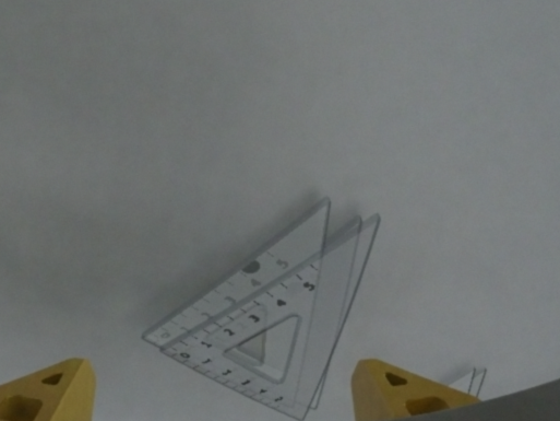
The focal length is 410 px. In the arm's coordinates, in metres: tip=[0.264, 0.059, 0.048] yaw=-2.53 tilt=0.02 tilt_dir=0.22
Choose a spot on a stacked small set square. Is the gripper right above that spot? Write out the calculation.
Stacked small set square: pixel (255, 271)
Where the gripper would land: (222, 335)
Error right in the picture ≈ 0.010 m
Error up in the picture ≈ 0.026 m
Picture right, in the arm's axes = (cos(yaw), sin(yaw)) = (cos(-2.53), sin(-2.53)) = (-0.819, -0.574)
Picture up, in the arm's axes = (-sin(yaw), cos(yaw)) = (0.574, -0.819)
Move = error right × picture right + error up × picture up = 0.010 × (-0.819, -0.574) + 0.026 × (0.574, -0.819) = (0.007, -0.027) m
Goal = tip + move = (0.264, 0.059) + (0.007, -0.027) = (0.271, 0.032) m
Distance to move = √(0.007² + (-0.027)²) = 0.028 m
Lined up (within 0.02 m)? 0.028 ≥ 0.02, so no
